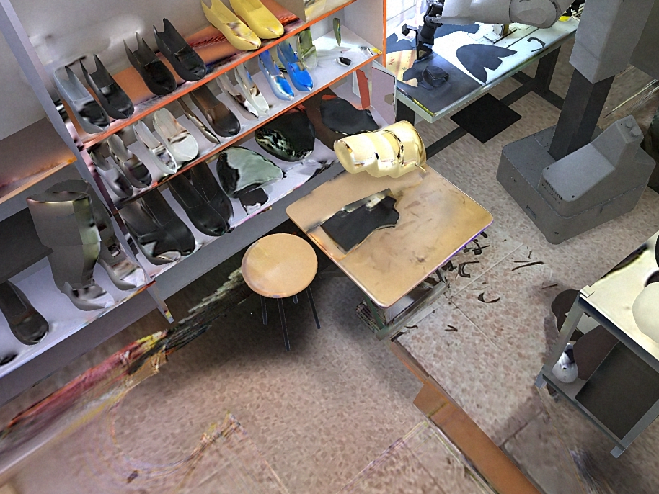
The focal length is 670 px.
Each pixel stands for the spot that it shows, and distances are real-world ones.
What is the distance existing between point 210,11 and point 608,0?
1403 millimetres

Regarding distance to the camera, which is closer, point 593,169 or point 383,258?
point 383,258

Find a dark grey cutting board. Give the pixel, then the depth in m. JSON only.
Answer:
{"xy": [445, 93], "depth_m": 2.688}

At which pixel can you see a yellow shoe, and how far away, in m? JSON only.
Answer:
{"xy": [241, 2], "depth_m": 2.317}

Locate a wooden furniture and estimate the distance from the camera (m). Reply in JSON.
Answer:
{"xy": [415, 235], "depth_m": 2.568}

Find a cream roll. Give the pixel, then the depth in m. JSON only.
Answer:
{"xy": [377, 151], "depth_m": 2.545}

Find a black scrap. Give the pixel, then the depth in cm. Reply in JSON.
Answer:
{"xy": [345, 222], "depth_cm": 261.9}

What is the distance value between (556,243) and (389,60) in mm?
1137

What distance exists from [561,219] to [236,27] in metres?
1.627

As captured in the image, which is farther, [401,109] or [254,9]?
[401,109]

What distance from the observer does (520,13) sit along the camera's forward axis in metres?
2.385

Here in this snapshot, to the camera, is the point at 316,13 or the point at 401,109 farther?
the point at 401,109

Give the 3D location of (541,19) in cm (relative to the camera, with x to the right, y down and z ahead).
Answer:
(74.2, -80.0, 235.5)

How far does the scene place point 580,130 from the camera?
9.559ft

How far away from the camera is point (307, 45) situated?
2.628 metres

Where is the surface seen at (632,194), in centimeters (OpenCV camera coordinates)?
(137.5, -23.7, 303.6)

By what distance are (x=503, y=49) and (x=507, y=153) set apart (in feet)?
1.699

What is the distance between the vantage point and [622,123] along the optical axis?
2678 millimetres

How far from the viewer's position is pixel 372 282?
245.8 cm

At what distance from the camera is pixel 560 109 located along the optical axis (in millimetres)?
3657

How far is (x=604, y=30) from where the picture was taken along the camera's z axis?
97.20 inches

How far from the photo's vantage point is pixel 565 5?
2.300 meters
